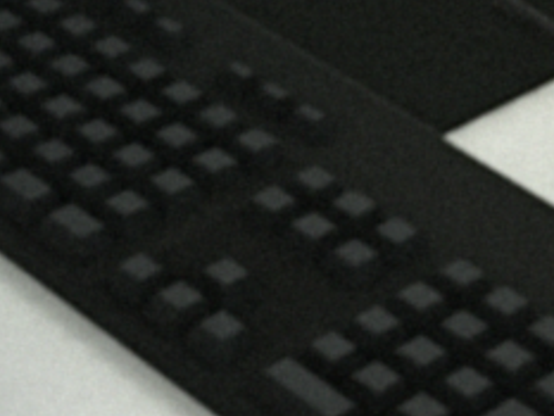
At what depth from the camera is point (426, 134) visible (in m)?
0.82

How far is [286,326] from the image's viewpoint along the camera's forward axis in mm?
726

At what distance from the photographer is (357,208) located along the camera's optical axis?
76.7 centimetres

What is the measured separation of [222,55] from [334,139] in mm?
66

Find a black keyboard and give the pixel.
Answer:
(165, 101)

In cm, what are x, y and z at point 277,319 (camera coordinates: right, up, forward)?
(0.0, -3.6, 72.9)

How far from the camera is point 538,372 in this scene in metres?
0.71

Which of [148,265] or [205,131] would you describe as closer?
[148,265]

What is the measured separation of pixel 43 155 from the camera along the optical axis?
2.570 ft

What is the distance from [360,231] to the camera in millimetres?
766

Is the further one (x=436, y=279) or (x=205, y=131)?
(x=205, y=131)

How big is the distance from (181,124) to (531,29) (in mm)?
163

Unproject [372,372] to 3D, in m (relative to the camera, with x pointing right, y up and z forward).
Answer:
(0.029, -0.050, 0.698)

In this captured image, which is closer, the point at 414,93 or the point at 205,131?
the point at 205,131

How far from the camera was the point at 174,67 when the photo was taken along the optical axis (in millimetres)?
848

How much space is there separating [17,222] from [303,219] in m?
0.10

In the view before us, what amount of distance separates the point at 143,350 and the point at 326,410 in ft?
0.24

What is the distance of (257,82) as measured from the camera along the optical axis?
0.83 meters
